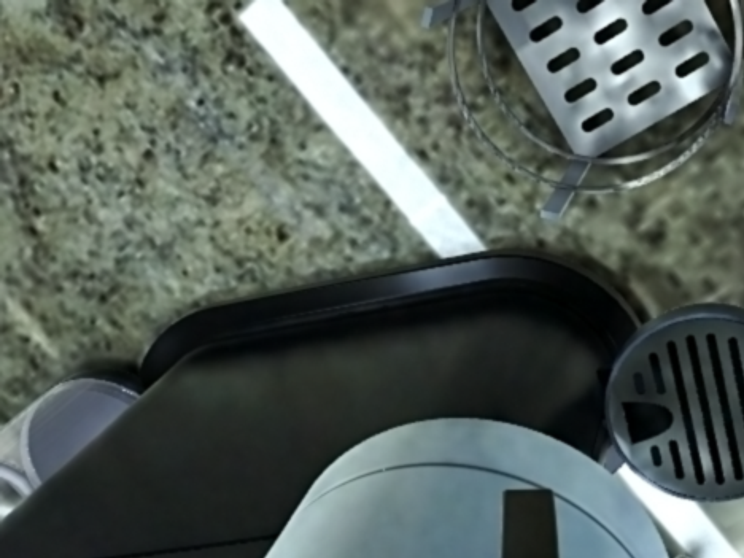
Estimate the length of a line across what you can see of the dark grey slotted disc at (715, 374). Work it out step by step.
True span ≈ 9.2 cm
Edge pixels: (691, 500), (730, 303)
Span in pixels = √((730 - 691)² + (500 - 303)²) = 201 px
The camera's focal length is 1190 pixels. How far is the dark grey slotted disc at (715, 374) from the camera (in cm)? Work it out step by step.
Distance from the camera = focal length × true span / span in pixels = 1190 × 9.2 / 201 = 54.5 cm
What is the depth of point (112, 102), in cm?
58.6
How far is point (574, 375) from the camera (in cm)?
51.6
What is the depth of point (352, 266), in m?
0.598
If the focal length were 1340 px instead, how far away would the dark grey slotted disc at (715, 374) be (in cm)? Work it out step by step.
Distance from the camera = focal length × true span / span in pixels = 1340 × 9.2 / 201 = 61.3 cm
